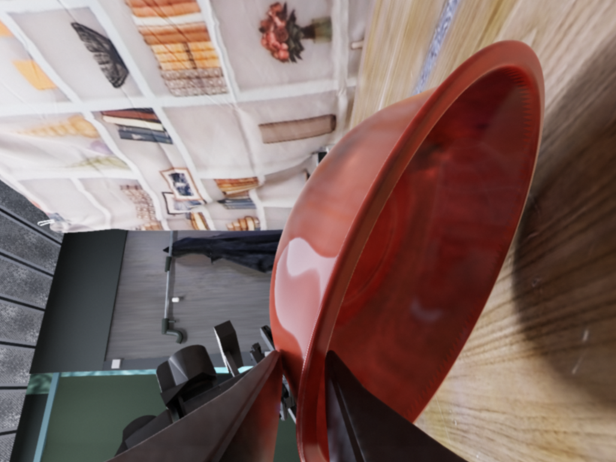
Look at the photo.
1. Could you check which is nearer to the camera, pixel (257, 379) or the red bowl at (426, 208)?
Pixel (257, 379).
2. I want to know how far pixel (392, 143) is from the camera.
7.9 cm.
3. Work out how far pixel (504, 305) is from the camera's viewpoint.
19.9 cm.
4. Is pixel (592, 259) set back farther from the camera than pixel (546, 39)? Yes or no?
No.
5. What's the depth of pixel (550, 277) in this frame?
16.2 cm.
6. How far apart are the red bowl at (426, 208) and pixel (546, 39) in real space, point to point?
9.5 cm.
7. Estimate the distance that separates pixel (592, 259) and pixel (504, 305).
6.9 cm.
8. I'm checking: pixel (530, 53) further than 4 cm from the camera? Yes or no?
Yes.
